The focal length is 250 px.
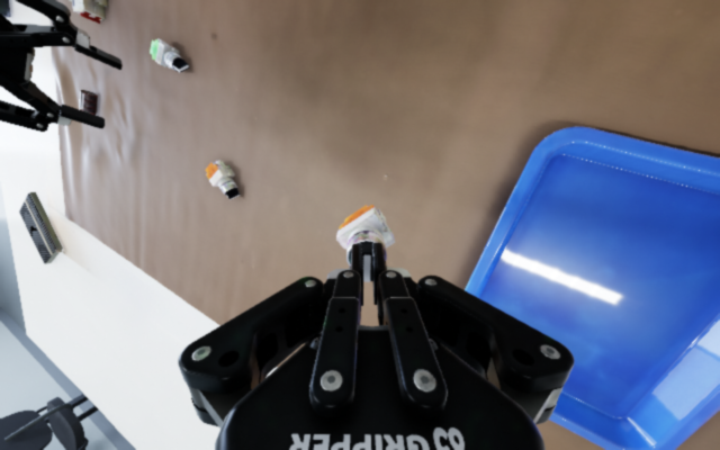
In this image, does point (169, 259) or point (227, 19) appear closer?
point (227, 19)

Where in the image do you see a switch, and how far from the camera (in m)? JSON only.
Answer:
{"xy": [216, 171], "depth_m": 0.470}

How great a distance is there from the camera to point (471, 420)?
0.208 feet

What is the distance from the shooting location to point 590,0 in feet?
0.83

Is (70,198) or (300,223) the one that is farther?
(70,198)

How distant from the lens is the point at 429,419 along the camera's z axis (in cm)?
6.4

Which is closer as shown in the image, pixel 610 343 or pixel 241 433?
pixel 241 433

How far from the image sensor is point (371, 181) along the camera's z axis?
38.2 centimetres

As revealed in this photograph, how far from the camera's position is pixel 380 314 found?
0.411 feet

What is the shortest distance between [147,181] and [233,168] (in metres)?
0.29

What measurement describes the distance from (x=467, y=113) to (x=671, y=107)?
18.8cm

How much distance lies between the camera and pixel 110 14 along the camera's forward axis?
0.55 meters

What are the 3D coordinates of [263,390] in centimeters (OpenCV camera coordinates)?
(-2.7, 4.7, 7.1)

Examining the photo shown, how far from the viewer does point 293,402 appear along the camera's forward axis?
6.8 centimetres

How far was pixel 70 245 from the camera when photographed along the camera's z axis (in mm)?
844

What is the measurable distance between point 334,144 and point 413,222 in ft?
0.58

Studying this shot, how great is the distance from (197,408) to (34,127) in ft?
1.42

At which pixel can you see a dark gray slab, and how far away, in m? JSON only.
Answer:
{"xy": [39, 225], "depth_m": 0.866}

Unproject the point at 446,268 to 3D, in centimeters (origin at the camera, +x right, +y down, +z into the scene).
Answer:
(12.5, 6.3, 35.9)
